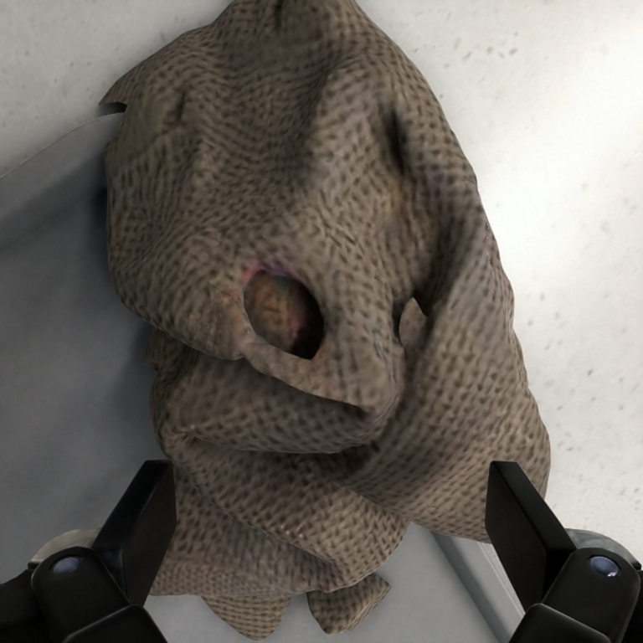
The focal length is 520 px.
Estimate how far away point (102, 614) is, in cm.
8.5
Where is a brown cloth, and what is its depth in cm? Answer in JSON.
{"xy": [336, 393], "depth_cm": 14.6}
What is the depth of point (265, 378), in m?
0.166
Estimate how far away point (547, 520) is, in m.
0.114
